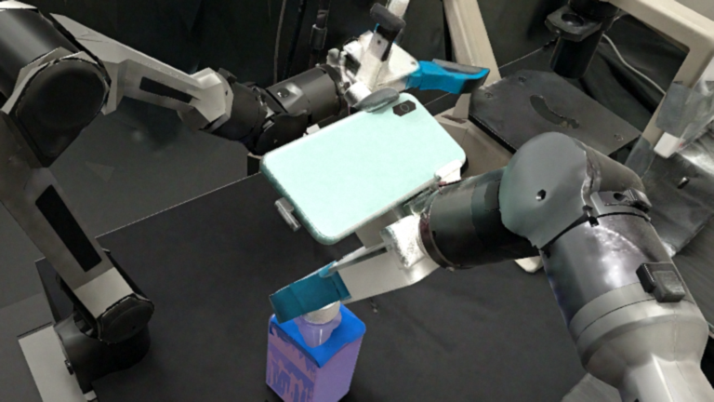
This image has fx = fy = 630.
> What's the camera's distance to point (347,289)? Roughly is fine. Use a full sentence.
The range from the camera to point (347,289) is 49 cm.
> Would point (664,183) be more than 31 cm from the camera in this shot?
Yes
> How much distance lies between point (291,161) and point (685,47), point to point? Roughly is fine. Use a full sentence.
The estimated distance from point (685,47) to point (291,161) is 47 cm.
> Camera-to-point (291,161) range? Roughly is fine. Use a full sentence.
From the lens, point (291,161) is about 41 cm away.
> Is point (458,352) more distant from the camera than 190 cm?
No
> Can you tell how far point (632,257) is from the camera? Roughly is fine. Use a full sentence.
Point (632,257) appears at a camera distance of 28 cm.
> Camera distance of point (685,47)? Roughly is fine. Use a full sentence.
Point (685,47) appears at a camera distance of 65 cm.
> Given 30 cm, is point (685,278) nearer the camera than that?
No
